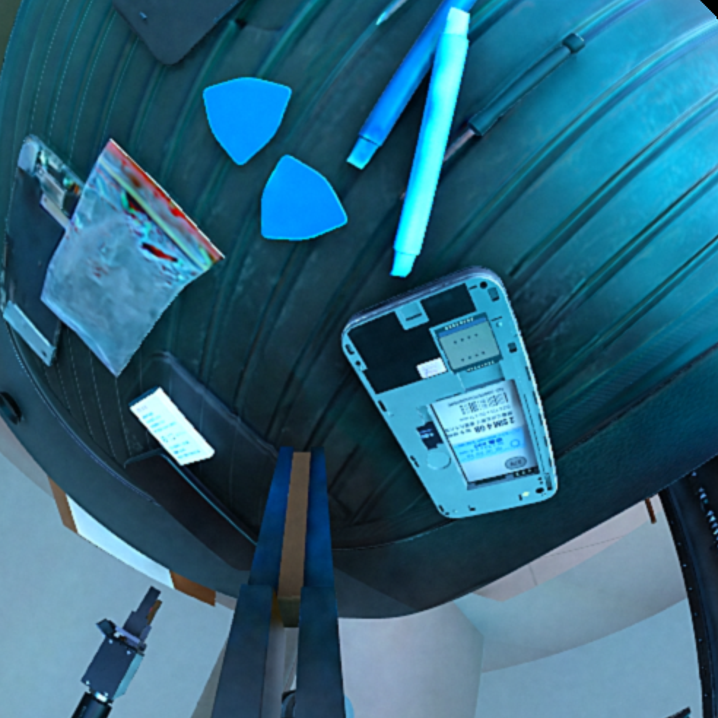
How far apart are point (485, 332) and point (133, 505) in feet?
1.089

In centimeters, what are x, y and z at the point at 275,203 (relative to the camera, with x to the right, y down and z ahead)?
(-2.7, -5.2, 11.3)

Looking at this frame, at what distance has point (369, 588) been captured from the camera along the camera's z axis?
0.253 m

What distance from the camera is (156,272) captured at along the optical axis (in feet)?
0.433

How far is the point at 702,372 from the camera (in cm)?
10.8

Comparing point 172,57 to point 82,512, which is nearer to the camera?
point 172,57

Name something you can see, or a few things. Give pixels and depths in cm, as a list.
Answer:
- screwdriver (523, 88): 7.7 cm
- clear zip bag (101, 283): 13.7 cm
- black phone (213, 533): 24.0 cm
- blue pick (256, 120): 9.8 cm
- silver open phone (463, 435): 14.3 cm

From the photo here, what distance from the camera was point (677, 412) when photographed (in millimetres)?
120

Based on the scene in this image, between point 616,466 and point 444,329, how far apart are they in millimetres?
117

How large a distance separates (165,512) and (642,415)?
1.108 feet

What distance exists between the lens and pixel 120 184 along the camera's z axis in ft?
0.369

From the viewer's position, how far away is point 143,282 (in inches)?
5.32

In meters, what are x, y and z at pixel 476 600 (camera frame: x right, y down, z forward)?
(0.639, 1.233, 1.553)

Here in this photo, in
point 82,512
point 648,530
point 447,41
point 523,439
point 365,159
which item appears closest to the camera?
point 447,41

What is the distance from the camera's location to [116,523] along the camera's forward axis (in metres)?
0.326

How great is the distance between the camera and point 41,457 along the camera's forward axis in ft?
0.976

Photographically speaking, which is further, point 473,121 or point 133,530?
point 133,530

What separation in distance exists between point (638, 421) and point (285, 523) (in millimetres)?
149
